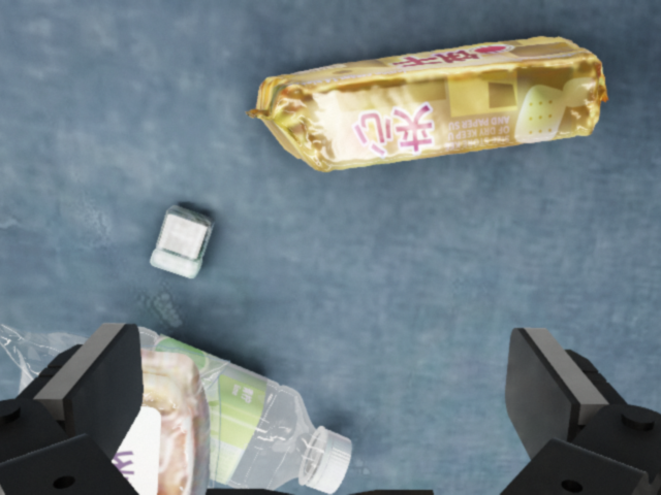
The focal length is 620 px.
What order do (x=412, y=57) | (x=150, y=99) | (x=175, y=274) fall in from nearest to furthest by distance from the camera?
(x=412, y=57) < (x=150, y=99) < (x=175, y=274)

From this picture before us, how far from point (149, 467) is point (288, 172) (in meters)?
0.178

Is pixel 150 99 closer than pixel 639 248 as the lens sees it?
Yes

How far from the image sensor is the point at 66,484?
77mm

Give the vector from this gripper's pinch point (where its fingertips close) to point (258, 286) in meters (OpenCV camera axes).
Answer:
(-0.043, -0.001, 0.238)

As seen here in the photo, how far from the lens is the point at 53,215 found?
0.375m

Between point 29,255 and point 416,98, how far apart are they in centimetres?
24.9

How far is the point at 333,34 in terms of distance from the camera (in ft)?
1.155

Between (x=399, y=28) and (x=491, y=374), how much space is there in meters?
0.226

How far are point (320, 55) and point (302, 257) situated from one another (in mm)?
120

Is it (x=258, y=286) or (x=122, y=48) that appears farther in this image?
(x=258, y=286)

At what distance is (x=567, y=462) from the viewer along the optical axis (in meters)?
0.080

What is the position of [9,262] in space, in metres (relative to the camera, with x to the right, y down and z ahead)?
(-0.194, 0.009, 0.382)

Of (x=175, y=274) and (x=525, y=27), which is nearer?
(x=525, y=27)

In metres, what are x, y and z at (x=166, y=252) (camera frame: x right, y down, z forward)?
(-0.095, 0.003, 0.366)

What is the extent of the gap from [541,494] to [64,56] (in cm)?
35.5

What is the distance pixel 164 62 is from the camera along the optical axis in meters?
0.354

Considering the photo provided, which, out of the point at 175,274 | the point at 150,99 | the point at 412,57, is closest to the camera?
the point at 412,57

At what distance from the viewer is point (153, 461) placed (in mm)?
313

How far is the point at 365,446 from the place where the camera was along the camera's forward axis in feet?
1.381

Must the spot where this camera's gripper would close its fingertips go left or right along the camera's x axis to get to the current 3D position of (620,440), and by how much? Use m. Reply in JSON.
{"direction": "right", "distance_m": 0.045}

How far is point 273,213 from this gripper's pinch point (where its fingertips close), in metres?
0.234

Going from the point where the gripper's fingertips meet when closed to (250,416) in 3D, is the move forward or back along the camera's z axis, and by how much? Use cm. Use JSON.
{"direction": "forward", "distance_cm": 20.3}

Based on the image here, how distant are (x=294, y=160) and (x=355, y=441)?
19.3 cm

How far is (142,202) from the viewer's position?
0.374m

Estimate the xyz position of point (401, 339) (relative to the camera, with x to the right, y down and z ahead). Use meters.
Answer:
(0.046, 0.060, 0.401)

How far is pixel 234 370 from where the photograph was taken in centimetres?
38.6
